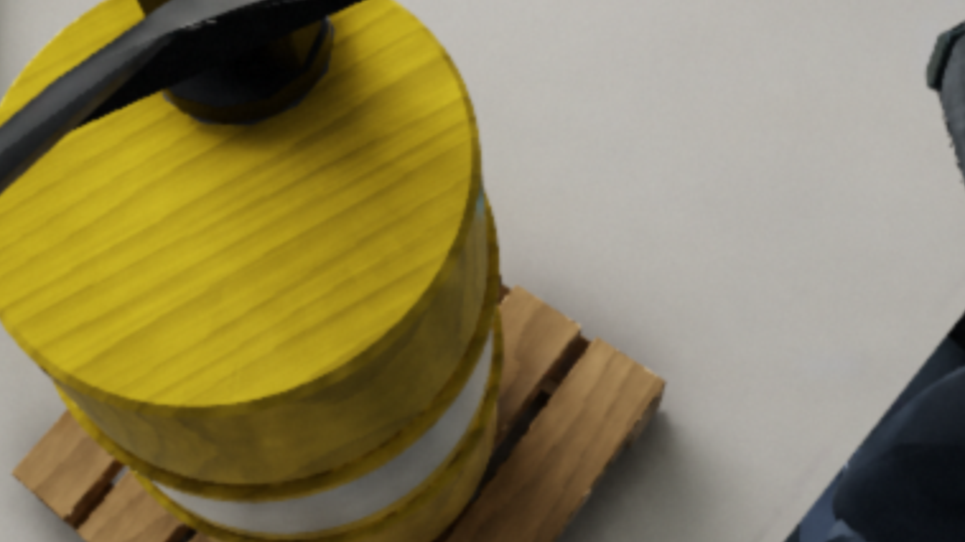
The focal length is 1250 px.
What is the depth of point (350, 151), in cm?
14.1
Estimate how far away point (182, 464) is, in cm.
14.8
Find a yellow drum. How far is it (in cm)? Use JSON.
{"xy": [215, 276], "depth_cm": 13.6}
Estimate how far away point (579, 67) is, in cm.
26.1
